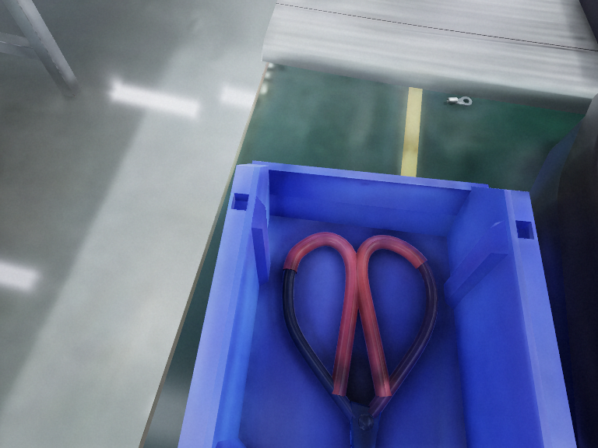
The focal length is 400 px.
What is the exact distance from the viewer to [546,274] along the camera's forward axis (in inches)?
7.30

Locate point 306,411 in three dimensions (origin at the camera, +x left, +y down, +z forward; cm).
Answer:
(-0.3, 8.8, 18.8)

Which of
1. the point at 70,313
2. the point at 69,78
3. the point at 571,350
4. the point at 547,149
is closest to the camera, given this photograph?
the point at 571,350

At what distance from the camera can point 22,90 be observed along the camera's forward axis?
1.291 meters

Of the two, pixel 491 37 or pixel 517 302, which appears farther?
pixel 491 37

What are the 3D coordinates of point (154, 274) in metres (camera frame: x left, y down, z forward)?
(0.375, 0.131, 1.046)

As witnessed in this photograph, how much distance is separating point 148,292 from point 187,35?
37.54 inches

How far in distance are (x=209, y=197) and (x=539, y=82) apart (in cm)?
97.7

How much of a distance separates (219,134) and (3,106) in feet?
2.229

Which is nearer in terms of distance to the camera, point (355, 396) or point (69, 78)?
point (355, 396)

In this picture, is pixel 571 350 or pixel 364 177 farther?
pixel 364 177

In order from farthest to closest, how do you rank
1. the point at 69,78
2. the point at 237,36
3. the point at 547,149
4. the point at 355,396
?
the point at 237,36
the point at 69,78
the point at 547,149
the point at 355,396

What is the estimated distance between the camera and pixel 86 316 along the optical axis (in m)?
0.989

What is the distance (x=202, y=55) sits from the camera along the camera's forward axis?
1407 millimetres

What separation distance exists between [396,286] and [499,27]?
22.0cm

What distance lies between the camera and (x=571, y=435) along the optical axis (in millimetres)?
117

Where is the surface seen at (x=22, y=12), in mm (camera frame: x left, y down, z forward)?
(703, -539, 1022)

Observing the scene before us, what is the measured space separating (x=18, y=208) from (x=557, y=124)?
1.261 m

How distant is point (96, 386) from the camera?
921 mm

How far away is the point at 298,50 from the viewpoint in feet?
0.929

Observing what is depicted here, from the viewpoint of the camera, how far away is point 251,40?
1.454m

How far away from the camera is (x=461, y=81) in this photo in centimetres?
28.0

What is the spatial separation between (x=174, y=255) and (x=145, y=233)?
0.104m
